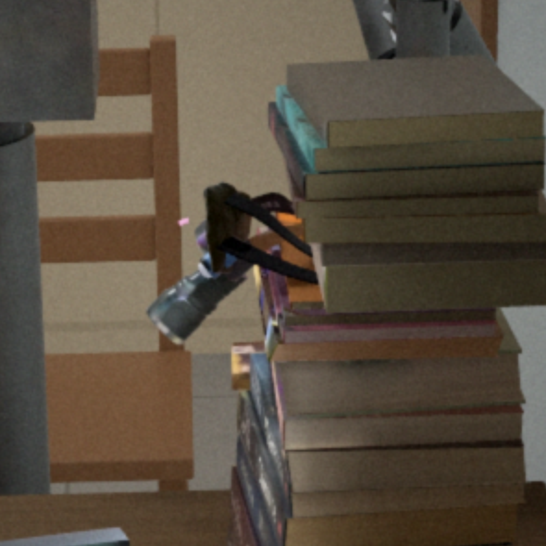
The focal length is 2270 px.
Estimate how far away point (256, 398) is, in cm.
170.9
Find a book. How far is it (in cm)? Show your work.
Position in the image: (354, 469)
Edges: (287, 471), (523, 461)
Apparent span = sqrt((523 - 287)**2 + (471 - 461)**2) = 236 px
Actual span ~ 15.7 cm
Depth = focal length * actual span / apparent span = 2270 * 15.7 / 236 = 151.0 cm
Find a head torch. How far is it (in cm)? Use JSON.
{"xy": [180, 310], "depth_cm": 159.1}
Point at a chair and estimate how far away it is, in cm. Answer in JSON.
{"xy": [110, 235], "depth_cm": 319.3}
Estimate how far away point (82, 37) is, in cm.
208.8
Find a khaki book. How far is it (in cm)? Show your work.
Position in the image: (408, 115)
Edges: (298, 106), (527, 95)
Apparent span = sqrt((527 - 298)**2 + (106 - 95)**2) = 229 px
Actual span ~ 15.1 cm
Depth = focal length * actual span / apparent span = 2270 * 15.1 / 229 = 149.7 cm
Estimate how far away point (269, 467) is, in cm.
161.2
